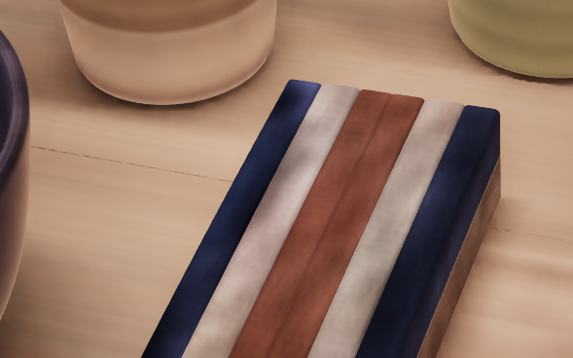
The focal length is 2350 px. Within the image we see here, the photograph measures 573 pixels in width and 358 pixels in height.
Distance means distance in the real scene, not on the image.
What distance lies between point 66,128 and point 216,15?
2.15 inches

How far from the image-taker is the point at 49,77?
0.68 metres

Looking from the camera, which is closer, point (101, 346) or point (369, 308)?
point (369, 308)

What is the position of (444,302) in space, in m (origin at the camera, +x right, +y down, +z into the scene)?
(0.038, 0.030, 0.573)

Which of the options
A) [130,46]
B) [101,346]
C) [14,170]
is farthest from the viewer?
[130,46]

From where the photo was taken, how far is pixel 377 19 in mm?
689

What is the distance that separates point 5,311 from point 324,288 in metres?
0.09

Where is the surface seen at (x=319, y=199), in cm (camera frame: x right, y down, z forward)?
(0.8, 0.5, 57.7)

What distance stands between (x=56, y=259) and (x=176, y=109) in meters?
0.07

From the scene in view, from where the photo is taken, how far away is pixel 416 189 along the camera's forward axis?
57.8 centimetres

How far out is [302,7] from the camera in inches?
27.42

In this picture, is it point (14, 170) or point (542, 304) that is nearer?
point (14, 170)

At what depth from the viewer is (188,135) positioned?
0.65m

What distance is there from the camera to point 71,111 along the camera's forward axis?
663mm

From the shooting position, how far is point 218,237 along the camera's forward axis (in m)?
0.57

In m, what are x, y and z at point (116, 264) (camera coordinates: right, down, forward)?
(-0.044, 0.022, 0.611)

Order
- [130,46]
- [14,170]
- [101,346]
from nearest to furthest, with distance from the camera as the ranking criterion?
[14,170], [101,346], [130,46]

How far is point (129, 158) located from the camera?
64.5 centimetres

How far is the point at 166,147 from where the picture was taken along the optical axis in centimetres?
64.8

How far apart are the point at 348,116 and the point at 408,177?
0.098 ft

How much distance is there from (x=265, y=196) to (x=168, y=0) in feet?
0.26

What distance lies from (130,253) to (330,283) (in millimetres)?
80

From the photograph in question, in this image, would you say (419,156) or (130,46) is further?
(130,46)
